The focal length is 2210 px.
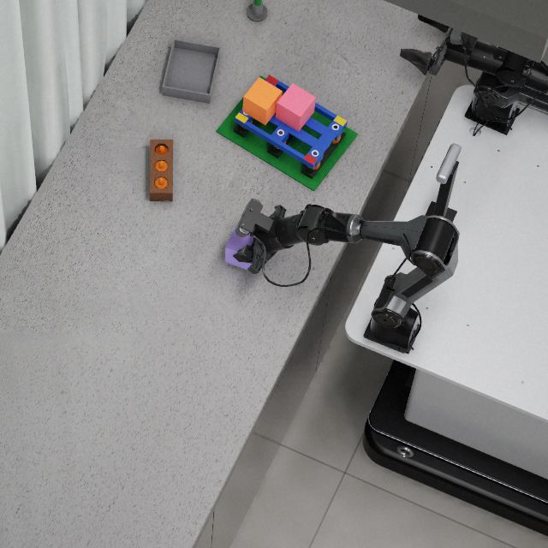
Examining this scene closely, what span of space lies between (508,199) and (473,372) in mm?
423

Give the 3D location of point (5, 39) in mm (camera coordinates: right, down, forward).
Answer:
(-492, -429, 4043)

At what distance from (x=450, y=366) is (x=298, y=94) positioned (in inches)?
25.39

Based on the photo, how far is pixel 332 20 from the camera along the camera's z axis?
15.787ft

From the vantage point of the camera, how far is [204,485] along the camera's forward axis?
169.53 inches

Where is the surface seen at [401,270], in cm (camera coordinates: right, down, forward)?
(26.8, -0.8, 465.4)

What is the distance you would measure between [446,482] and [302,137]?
39.42 inches

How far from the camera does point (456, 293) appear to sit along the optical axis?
4.635 m

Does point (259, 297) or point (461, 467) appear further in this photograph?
point (461, 467)

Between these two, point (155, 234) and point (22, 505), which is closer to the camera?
point (22, 505)

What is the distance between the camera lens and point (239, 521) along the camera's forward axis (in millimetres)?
4996

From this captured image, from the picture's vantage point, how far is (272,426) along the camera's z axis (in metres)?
4.878

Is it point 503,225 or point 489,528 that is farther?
point 489,528

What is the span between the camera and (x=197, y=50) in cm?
475.0

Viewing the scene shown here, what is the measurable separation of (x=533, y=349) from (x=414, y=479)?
73.1cm

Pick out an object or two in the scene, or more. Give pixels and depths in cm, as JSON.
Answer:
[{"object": "bin", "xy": [192, 60], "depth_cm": 474.2}, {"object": "pink block", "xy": [290, 105], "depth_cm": 456.5}, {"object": "orange block", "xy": [265, 94], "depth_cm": 457.4}, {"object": "plate", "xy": [254, 145], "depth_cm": 465.5}]

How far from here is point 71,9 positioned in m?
4.329

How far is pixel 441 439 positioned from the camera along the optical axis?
5.155 metres
